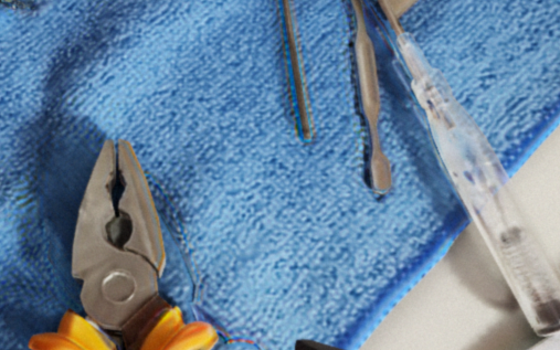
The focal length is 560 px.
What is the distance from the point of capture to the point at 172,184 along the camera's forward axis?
16.7 centimetres

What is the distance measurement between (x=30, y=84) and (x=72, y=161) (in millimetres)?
31

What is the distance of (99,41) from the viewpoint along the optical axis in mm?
184

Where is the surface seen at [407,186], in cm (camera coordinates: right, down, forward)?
(3.8, 0.4, 18.4)

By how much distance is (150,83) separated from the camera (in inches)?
7.12

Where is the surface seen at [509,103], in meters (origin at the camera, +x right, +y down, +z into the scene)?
(0.071, -0.022, 0.201)

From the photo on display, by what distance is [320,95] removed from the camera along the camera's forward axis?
0.629 feet

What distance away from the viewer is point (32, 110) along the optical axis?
6.75 inches

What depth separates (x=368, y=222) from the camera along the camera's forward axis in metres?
0.17

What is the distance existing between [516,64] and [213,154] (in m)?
0.11

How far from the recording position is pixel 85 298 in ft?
0.46

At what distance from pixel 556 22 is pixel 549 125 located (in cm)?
4.1

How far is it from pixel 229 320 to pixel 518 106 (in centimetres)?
11.7

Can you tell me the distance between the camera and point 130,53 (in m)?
0.18
